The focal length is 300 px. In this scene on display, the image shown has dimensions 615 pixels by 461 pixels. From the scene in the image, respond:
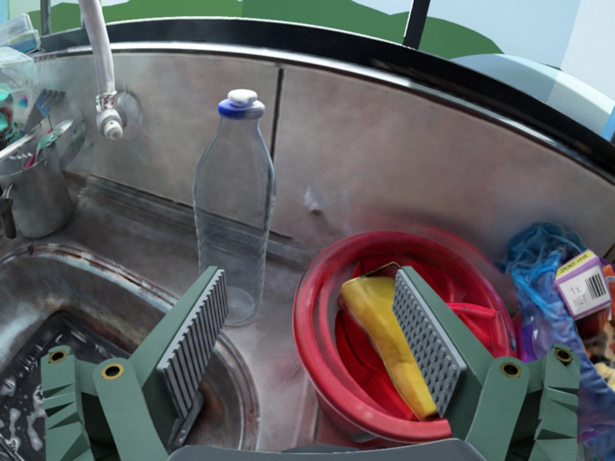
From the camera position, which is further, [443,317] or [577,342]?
[577,342]

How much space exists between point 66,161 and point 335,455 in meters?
0.472

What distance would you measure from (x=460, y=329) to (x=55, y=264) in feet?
1.525

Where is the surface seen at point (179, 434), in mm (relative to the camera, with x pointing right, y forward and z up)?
(-140, 261, -225)

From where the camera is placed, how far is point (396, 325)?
0.189 m

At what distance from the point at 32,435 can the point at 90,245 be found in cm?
27.3

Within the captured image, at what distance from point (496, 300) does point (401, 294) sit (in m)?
0.159

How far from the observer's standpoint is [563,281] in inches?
6.12

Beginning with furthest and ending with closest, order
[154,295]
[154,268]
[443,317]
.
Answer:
1. [154,268]
2. [154,295]
3. [443,317]

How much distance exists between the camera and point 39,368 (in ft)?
0.898

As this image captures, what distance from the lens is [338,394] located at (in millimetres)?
153

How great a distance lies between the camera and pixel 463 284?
0.812ft

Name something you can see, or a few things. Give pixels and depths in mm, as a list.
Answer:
- clear bottle (236,156): 183 mm
- small juice carton (584,273): 145 mm
- slotted spatula (35,116): 310 mm
- white tap (125,105): 289 mm

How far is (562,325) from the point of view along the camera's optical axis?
0.141 meters

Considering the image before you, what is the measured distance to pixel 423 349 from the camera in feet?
0.313

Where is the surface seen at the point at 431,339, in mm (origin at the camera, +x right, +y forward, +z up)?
(39, 87, -35)

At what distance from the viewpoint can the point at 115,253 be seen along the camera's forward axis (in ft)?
1.096

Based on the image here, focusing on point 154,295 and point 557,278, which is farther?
point 154,295
